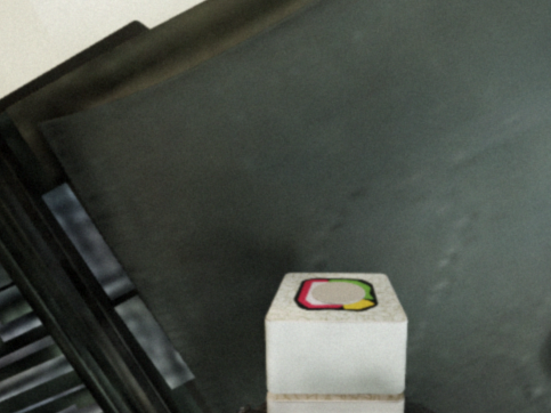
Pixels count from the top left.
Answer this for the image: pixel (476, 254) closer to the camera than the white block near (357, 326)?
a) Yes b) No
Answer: b
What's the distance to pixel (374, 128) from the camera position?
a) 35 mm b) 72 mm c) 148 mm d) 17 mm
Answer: c
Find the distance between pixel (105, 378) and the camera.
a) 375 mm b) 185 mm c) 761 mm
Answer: b
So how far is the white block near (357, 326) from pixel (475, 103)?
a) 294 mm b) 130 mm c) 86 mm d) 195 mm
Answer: b
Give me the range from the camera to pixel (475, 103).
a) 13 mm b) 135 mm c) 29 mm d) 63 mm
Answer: b
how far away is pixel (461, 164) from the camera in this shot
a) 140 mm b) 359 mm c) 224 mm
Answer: a
